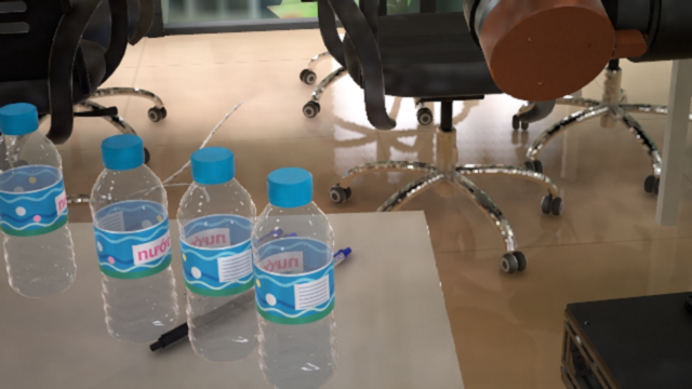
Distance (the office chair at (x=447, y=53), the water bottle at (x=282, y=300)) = 5.6 ft
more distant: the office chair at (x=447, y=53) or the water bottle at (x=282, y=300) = the office chair
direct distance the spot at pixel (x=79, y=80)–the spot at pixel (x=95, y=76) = 0.3 ft
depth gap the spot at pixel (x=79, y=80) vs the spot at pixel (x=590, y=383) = 2.1 ft
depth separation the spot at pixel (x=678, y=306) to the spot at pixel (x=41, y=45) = 1.8 ft
